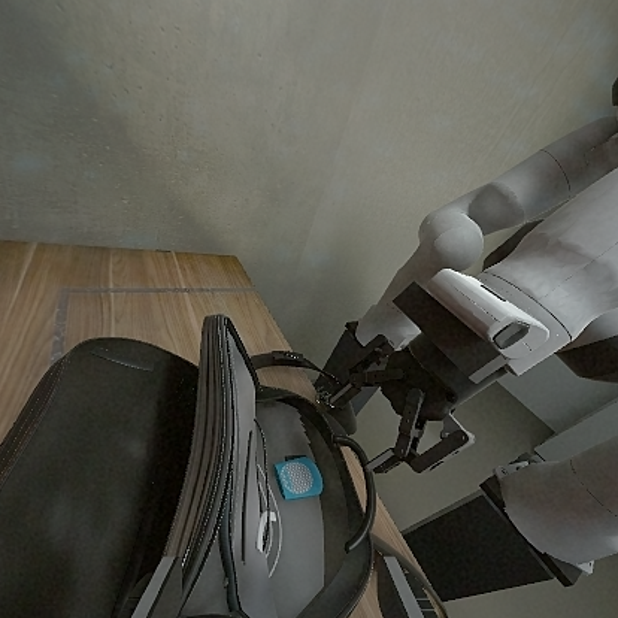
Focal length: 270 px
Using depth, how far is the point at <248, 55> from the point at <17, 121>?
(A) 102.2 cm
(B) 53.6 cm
B

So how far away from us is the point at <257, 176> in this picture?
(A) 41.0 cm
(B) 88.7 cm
B

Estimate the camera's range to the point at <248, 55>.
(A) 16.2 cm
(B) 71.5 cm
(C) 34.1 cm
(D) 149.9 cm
B

